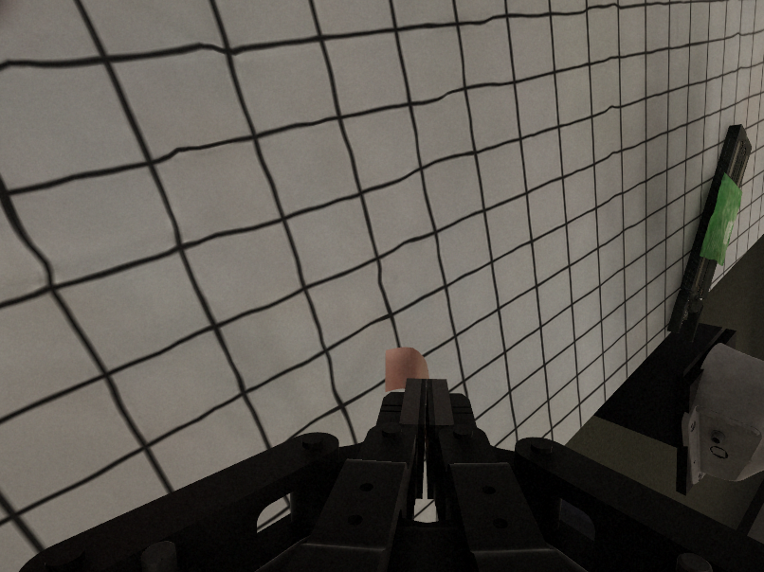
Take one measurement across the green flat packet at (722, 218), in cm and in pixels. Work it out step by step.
True size: about 10.0 cm
Opposite edges: (711, 259), (733, 181)
Size in the image = sqrt((733 - 711)^2 + (259 - 181)^2) = 81 px
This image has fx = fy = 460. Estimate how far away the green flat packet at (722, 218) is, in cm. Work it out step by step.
Depth = focal length * true size / size in the image = 460 * 10.0 / 81 = 56.8 cm
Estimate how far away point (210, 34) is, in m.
0.191
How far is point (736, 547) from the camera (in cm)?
7.8
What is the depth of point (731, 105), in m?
0.563
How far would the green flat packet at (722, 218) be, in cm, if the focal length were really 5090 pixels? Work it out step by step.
Depth = focal length * true size / size in the image = 5090 * 10.0 / 81 = 628.4 cm
